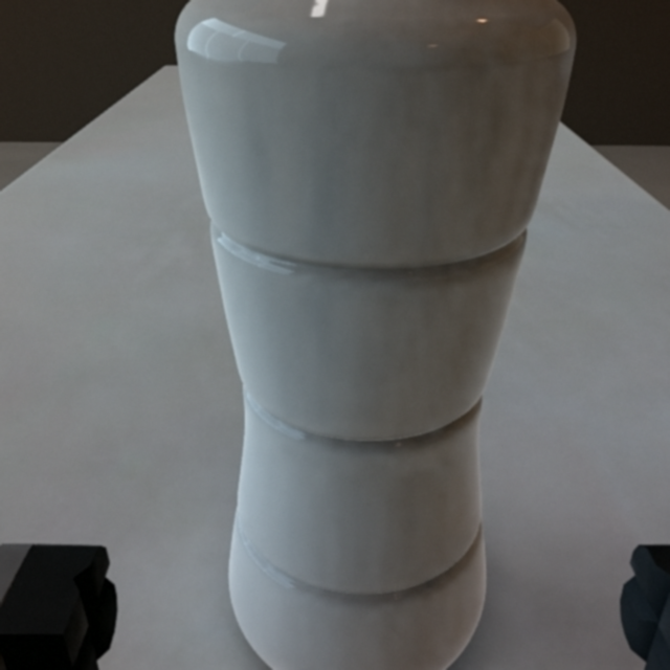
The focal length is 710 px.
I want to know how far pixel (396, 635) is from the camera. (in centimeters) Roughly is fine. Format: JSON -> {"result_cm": 15}
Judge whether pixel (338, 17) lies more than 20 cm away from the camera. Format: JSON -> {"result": false}
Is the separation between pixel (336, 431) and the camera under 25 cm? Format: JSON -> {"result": true}
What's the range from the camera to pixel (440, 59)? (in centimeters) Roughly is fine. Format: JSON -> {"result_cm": 9}
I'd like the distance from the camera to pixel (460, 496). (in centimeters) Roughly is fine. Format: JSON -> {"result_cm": 15}
